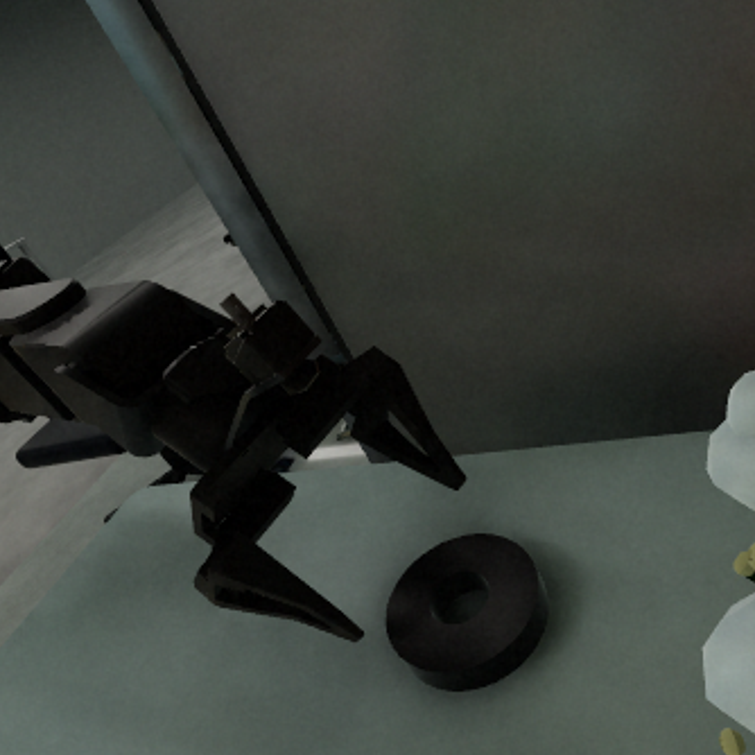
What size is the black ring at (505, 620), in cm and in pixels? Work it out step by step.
Actual span ≈ 7.9 cm
Edge pixels: (393, 650), (540, 577)
Span in pixels = √((540 − 393)² + (650 − 577)²) = 164 px
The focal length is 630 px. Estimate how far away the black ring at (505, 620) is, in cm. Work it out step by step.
Distance = focal length × actual span / span in pixels = 630 × 7.9 / 164 = 30.3 cm
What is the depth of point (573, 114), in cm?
54.2
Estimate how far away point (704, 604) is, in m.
0.273
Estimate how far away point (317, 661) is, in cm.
34.1
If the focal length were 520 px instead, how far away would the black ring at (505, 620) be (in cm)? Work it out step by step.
Distance = focal length × actual span / span in pixels = 520 × 7.9 / 164 = 25.0 cm
